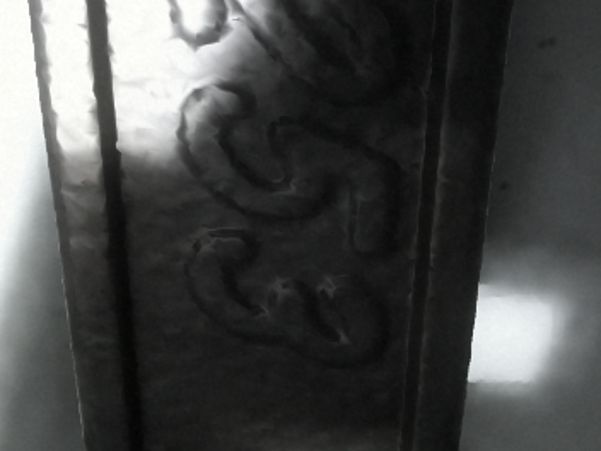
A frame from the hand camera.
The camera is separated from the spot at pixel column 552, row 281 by 18.1 centimetres.
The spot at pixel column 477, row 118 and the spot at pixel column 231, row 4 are 2.9 centimetres apart.
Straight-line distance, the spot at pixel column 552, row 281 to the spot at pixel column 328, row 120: 6.4 centimetres.
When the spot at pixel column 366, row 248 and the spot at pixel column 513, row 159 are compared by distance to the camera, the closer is the spot at pixel column 366, row 248.
